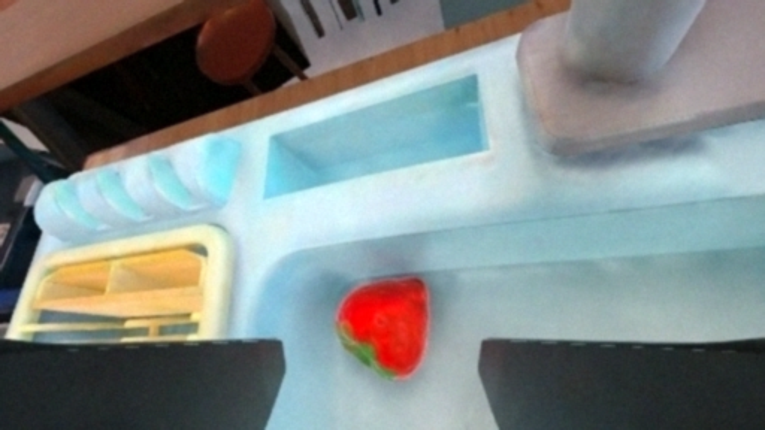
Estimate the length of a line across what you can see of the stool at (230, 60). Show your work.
True size ~ 22.2 cm
Edges: (204, 73), (274, 41)
Size in the image = sqrt((274 - 204)**2 + (73 - 41)**2) = 77 px
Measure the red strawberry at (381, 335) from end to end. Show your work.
True size ~ 3.9 cm
Edges: (381, 279), (381, 377)
Size in the image = 377 - 279 = 98 px
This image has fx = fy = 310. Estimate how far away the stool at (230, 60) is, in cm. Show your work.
Depth = focal length * true size / size in the image = 310 * 22.2 / 77 = 89.4 cm
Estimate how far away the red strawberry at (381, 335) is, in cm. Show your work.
Depth = focal length * true size / size in the image = 310 * 3.9 / 98 = 12.3 cm
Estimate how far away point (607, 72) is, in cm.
8.6
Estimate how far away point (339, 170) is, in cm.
17.0
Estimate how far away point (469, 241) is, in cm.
11.1
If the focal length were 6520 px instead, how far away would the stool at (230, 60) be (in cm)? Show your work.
Depth = focal length * true size / size in the image = 6520 * 22.2 / 77 = 1879.8 cm
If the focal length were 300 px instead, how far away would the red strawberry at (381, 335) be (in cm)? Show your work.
Depth = focal length * true size / size in the image = 300 * 3.9 / 98 = 11.9 cm
